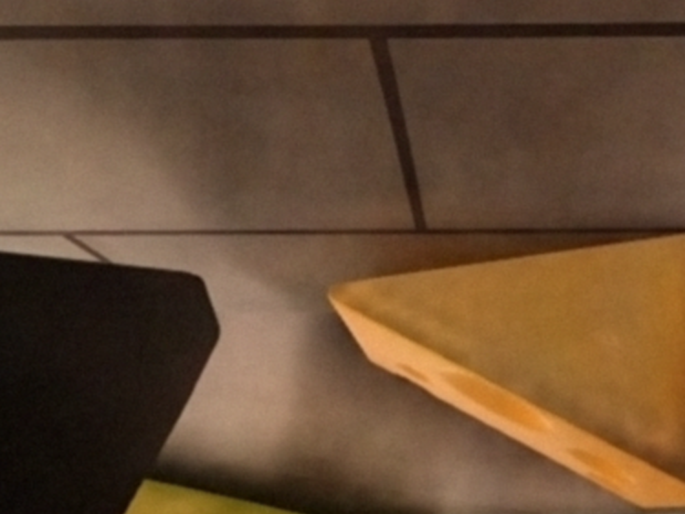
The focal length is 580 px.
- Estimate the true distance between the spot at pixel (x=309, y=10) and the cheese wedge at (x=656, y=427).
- 5.8 cm
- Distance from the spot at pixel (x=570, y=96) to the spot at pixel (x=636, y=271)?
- 3.2 cm
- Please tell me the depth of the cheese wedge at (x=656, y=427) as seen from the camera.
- 6.3 cm
